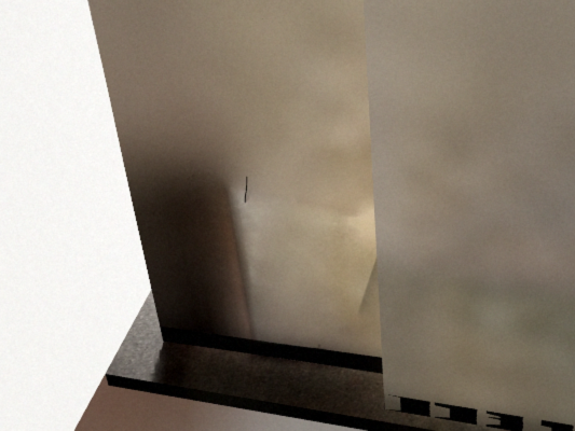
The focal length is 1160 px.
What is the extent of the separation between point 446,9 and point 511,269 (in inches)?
32.49

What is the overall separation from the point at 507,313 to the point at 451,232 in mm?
323

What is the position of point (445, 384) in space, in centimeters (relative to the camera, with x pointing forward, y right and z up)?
(357.5, 48.5, -52.0)

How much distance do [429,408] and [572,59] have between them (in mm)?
1385

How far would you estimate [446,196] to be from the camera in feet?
10.148

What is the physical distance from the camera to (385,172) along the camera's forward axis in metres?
3.101

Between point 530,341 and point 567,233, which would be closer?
point 567,233

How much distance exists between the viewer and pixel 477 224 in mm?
3124

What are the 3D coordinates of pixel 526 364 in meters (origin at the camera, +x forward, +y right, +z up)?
(3.415, 0.706, -0.440)

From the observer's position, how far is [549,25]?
105.26 inches

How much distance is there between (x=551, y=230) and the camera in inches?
120.50

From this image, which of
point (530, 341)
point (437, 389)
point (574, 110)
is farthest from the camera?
point (437, 389)

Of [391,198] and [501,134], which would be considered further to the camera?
[391,198]

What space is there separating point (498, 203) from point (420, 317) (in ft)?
1.705

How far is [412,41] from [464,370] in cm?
115.4

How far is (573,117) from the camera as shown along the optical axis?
9.241 ft

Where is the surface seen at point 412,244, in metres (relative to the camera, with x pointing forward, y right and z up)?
(3.238, 0.349, -0.080)

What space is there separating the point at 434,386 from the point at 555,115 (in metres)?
1.107

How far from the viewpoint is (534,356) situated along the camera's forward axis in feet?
11.098

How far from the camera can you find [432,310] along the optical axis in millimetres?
3386

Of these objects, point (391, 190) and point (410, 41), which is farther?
point (391, 190)

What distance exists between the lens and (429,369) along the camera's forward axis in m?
3.550

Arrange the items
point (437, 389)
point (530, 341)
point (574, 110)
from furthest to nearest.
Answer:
point (437, 389)
point (530, 341)
point (574, 110)
